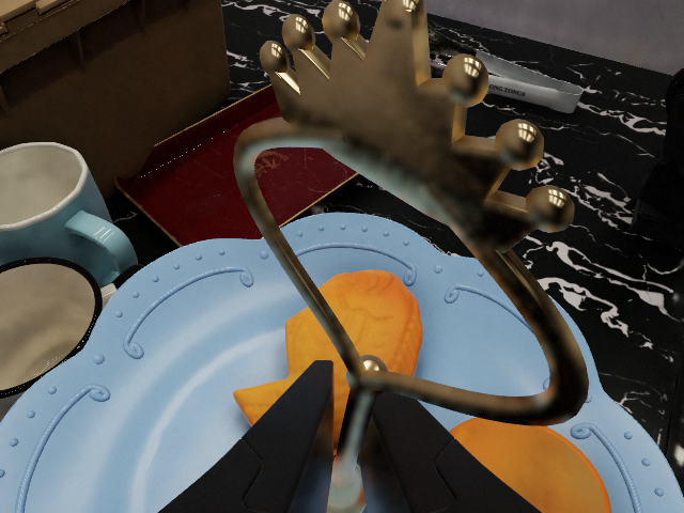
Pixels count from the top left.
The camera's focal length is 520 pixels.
the spot at [429, 448] depth estimate = 73 mm
the spot at [634, 455] to the spot at [151, 348] straight line = 126 mm
closest between the spot at [634, 455] and the spot at [523, 259] = the spot at [634, 455]
the spot at [81, 221] camera depth = 322 mm
the spot at [384, 234] distance to camera = 161 mm
